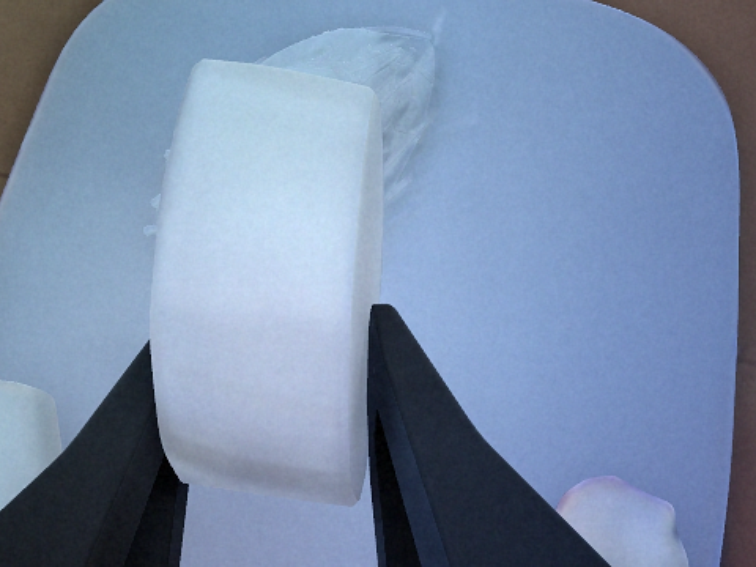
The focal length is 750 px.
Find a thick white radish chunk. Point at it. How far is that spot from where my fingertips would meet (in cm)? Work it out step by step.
Where the fingertips would meet: pixel (279, 337), depth ≈ 11.4 cm
Thick white radish chunk: pixel (262, 266), depth ≈ 8.3 cm
Ahead = object depth − fingertip depth = 8.3 − 11.4 = -3.1 cm
Right of the fingertips ≈ -0.1 cm
Down from the fingertips ≈ -1.0 cm
Distance = √(ahead² + right² + down²) = √((-3.1)² + (-0.1)² + (-1.0)²) = 3.3 cm
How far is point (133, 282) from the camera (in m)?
0.218
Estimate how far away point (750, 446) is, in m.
0.194
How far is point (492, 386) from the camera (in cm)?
19.9
